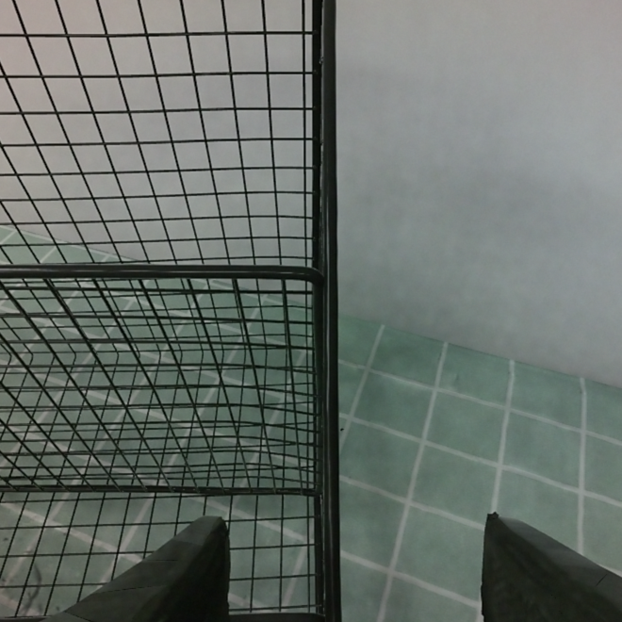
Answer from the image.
- What's the camera's distance to the black wire rack at (325, 235)?
- 13 cm
- Range to the point at (568, 494)?
- 28 cm
- Seen from the camera, which is farther off, the point at (575, 338) or the point at (493, 603)?
- the point at (575, 338)
- Please report the distance between the lens and the point at (186, 251).
- 38 cm
- Depth comparison between the point at (79, 428) and the point at (202, 22): which is farther?
- the point at (79, 428)
- Depth to the point at (585, 389), please.
- 32 cm
- distance from the point at (493, 603) to the point at (585, 389)?
- 28 cm
